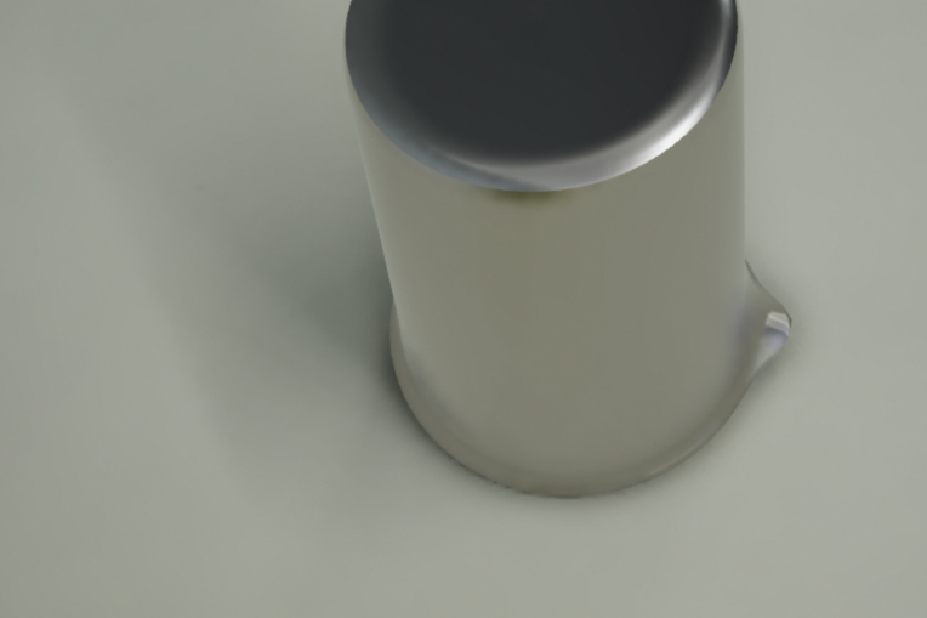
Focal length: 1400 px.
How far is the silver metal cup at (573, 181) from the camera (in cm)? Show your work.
Real size ≈ 4.6 cm
Endpoints: (375, 215), (744, 152)
Apparent size = sqrt((744 - 375)^2 + (215 - 152)^2) = 374 px
Depth = focal length * real size / apparent size = 1400 * 4.6 / 374 = 17.2 cm
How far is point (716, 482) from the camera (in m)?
0.217
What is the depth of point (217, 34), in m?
0.261
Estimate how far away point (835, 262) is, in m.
0.232
